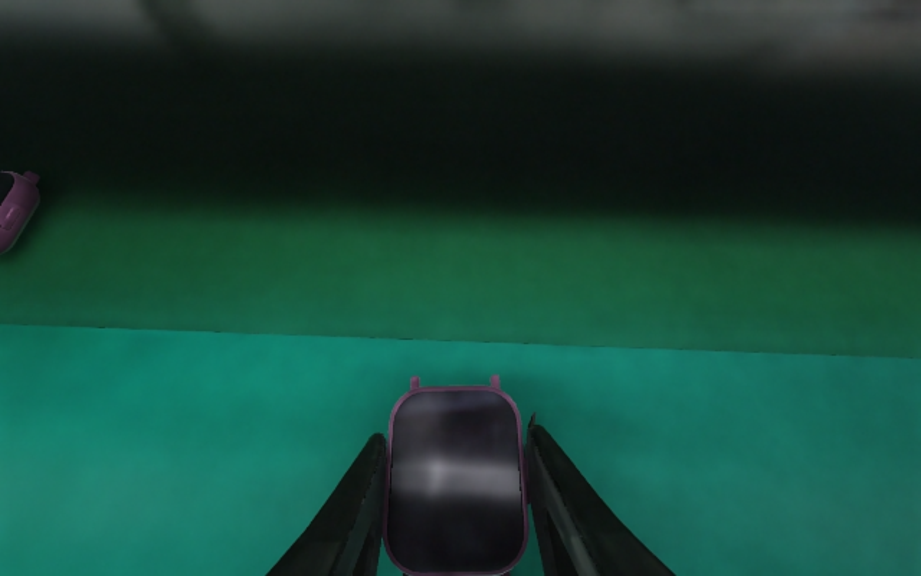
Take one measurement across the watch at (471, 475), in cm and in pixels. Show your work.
Real size ≈ 3.7 cm
Opposite edges: (385, 475), (528, 475)
Size in the image = 528 - 385 = 143 px
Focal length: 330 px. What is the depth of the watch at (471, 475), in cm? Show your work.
Depth = focal length × real size / size in the image = 330 × 3.7 / 143 = 8.5 cm
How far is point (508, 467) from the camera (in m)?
0.086
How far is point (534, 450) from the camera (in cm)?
8.4
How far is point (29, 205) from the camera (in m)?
0.160
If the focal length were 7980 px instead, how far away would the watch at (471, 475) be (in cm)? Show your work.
Depth = focal length × real size / size in the image = 7980 × 3.7 / 143 = 206.5 cm
